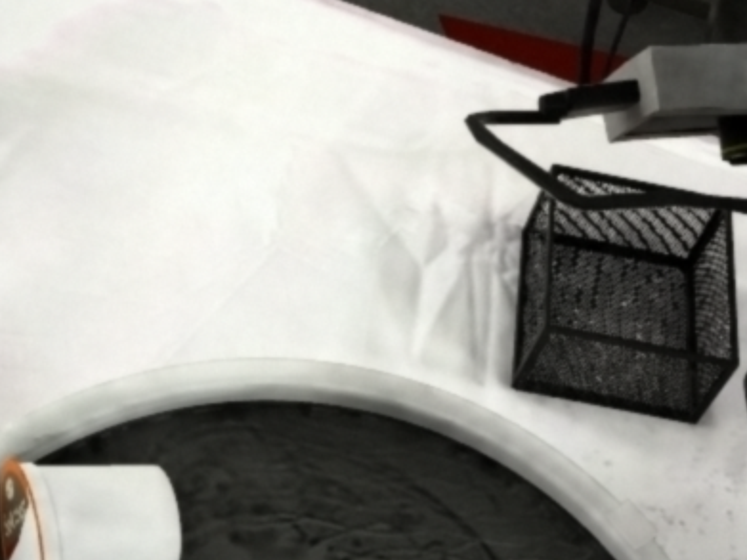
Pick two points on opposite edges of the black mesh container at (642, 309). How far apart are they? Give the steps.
True span ≈ 11.8 cm
Edges: (518, 295), (737, 320)
Span in pixels = √((737 − 518)² + (320 − 295)²) = 220 px
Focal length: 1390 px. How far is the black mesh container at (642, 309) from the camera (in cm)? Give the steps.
Depth = focal length × true span / span in pixels = 1390 × 11.8 / 220 = 74.6 cm
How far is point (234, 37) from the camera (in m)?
0.814
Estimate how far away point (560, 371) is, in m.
0.735
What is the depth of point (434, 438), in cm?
49.0
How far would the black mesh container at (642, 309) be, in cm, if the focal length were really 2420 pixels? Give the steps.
Depth = focal length × true span / span in pixels = 2420 × 11.8 / 220 = 129.8 cm
